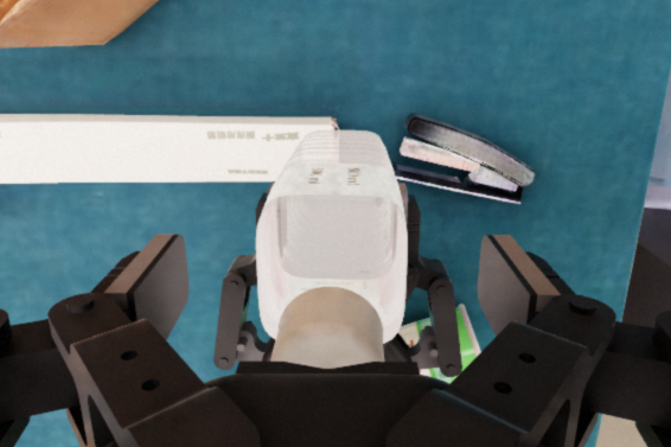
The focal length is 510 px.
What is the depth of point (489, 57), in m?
0.407
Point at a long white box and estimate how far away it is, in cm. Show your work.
Location: (43, 149)
Endpoints: (138, 115), (138, 182)
Span in the image = 182 - 115 = 67 px
Real span ~ 5.6 cm
Distance = focal length * real span / span in the image = 510 * 5.6 / 67 = 42.6 cm
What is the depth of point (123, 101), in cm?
43.2
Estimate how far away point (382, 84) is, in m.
0.417
